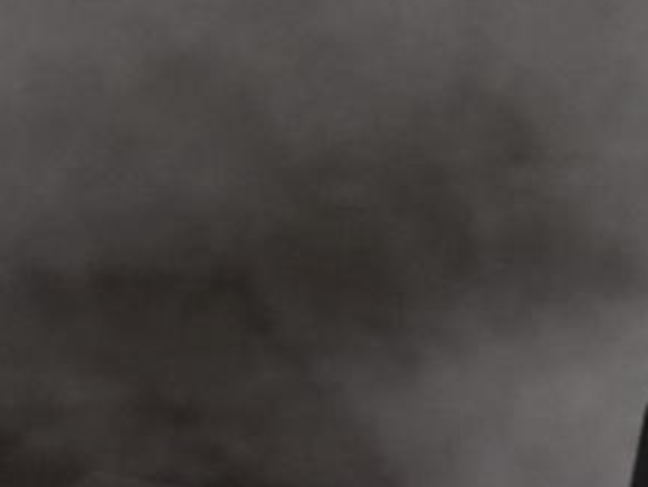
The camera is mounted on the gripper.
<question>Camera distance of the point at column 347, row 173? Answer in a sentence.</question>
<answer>The camera is 3.8 inches from the point at column 347, row 173.</answer>
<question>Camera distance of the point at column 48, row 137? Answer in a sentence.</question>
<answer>The camera is 3.5 inches from the point at column 48, row 137.</answer>
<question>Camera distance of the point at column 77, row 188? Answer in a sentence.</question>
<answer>The camera is 3.8 inches from the point at column 77, row 188.</answer>
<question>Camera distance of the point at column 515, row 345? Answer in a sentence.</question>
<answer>The camera is 4.8 inches from the point at column 515, row 345.</answer>
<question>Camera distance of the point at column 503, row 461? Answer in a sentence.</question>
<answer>The camera is 5.8 inches from the point at column 503, row 461.</answer>
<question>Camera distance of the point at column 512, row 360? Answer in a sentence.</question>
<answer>The camera is 5.0 inches from the point at column 512, row 360.</answer>
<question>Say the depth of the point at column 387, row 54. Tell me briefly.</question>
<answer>Around 3.3 inches.</answer>
